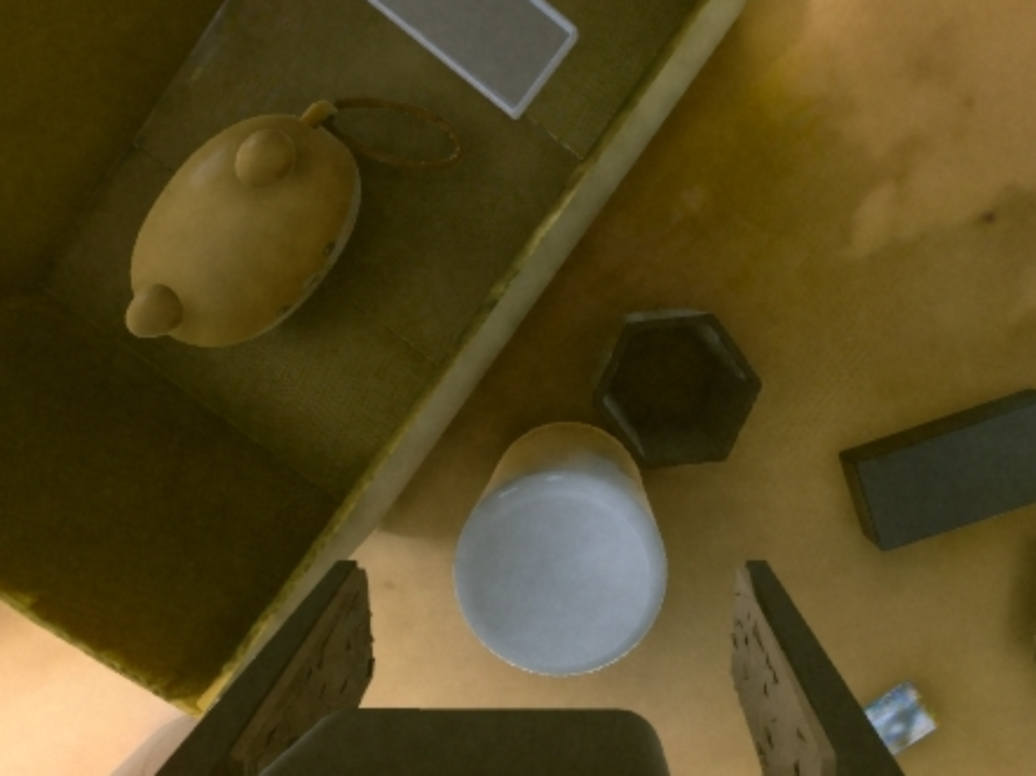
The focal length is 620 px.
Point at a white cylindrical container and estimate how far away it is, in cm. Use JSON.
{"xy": [551, 598], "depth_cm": 14.7}
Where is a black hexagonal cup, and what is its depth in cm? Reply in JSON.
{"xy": [662, 402], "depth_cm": 19.3}
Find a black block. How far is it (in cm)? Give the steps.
Pixel: (891, 493)
Edges: (946, 415), (981, 520)
Size in the image = sqrt((981 - 946)^2 + (520 - 415)^2) = 111 px
Actual size ≈ 3.3 cm
Distance from the camera = focal length * actual size / size in the image = 620 * 3.3 / 111 = 18.4 cm
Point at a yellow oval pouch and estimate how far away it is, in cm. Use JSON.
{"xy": [209, 282], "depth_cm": 14.4}
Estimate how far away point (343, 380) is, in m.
0.20
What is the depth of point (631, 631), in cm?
14.6
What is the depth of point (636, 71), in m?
0.19
